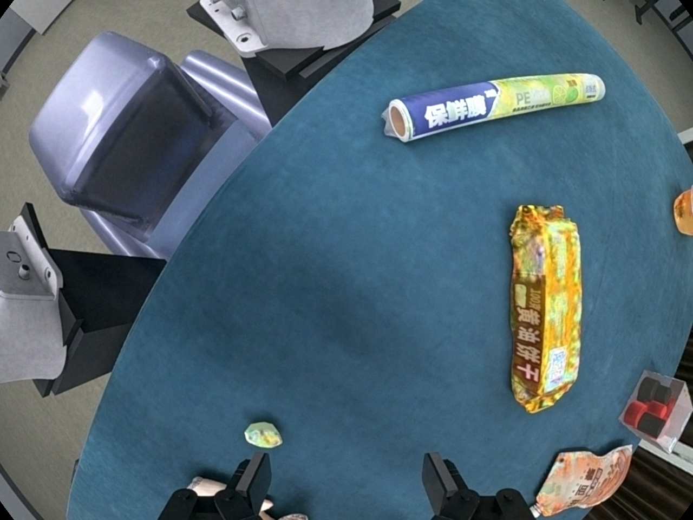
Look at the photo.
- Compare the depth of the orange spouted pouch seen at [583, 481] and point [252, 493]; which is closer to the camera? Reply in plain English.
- Between the orange spouted pouch seen at [583, 481] and point [252, 493], the one closer to the camera is point [252, 493].
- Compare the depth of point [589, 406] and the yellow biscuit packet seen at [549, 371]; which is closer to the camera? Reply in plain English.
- Between point [589, 406] and the yellow biscuit packet seen at [549, 371], the one closer to the camera is the yellow biscuit packet seen at [549, 371].
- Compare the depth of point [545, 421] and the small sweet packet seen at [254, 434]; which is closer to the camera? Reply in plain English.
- Between point [545, 421] and the small sweet packet seen at [254, 434], the one closer to the camera is the small sweet packet seen at [254, 434].
